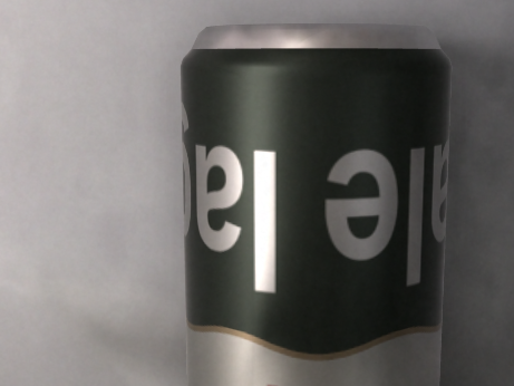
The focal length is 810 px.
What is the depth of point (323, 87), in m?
0.144
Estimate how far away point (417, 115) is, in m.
0.152
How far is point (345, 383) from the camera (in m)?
0.155
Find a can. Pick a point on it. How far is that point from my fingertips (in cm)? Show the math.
Where the fingertips would meet: pixel (324, 349), depth ≈ 12.4 cm
Can: pixel (307, 330), depth ≈ 15.3 cm
Ahead = object depth - fingertip depth = 15.3 - 12.4 = 2.9 cm
Right of the fingertips ≈ -0.1 cm
Down from the fingertips ≈ 0.2 cm
Total distance = sqrt(ahead^2 + right^2 + down^2) = sqrt(2.9^2 + (-0.1)^2 + 0.2^2) = 2.9 cm
